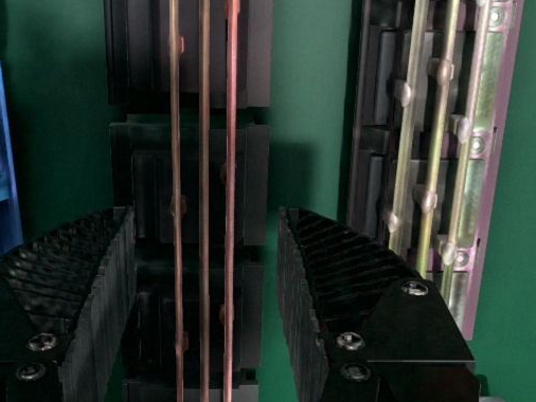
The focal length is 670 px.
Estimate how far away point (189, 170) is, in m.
0.223
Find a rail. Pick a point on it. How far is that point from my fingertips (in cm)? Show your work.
Where the fingertips would meet: at (206, 251), depth ≈ 18.0 cm
Rail: at (179, 21), depth ≈ 20.6 cm
Ahead = object depth − fingertip depth = 20.6 − 18.0 = 2.6 cm
Right of the fingertips ≈ -0.9 cm
Down from the fingertips ≈ -6.8 cm
Distance = √(ahead² + right² + down²) = √(2.6² + (-0.9)² + (-6.8)²) = 7.3 cm
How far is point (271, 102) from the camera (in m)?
0.242
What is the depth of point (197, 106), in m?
0.225
